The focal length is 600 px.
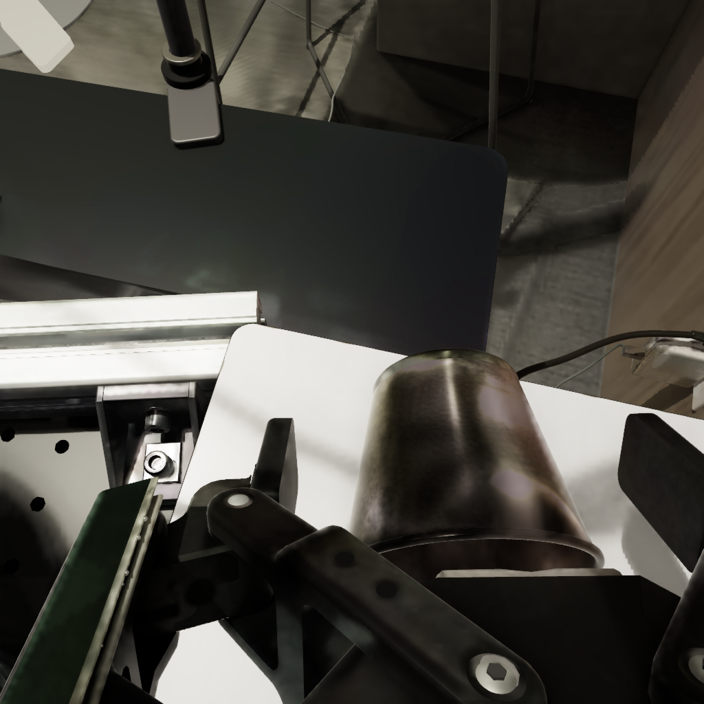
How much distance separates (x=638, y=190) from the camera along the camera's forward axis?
1.15m

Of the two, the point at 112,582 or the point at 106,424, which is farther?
the point at 106,424

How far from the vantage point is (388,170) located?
341mm

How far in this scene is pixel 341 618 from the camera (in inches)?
3.20

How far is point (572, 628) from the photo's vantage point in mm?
84

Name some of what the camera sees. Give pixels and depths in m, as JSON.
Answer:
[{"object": "chair", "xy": [491, 126], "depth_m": 0.903}]

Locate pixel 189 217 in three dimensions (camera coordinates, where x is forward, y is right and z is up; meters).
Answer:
(0.326, -0.089, 0.073)

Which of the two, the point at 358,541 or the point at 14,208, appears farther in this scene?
the point at 14,208

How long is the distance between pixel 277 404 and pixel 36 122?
25.9cm

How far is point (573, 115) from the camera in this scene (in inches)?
52.10

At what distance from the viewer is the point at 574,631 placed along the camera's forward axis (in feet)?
0.28

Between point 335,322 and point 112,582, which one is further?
point 335,322

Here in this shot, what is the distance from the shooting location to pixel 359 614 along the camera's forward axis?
0.08 meters

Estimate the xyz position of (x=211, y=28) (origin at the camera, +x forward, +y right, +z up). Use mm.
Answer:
(1460, -342, 787)

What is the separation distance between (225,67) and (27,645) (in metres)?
1.06

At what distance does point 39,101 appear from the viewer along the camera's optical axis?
361 mm

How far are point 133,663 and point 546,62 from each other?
147.7 cm

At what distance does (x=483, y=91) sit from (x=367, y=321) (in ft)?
4.07
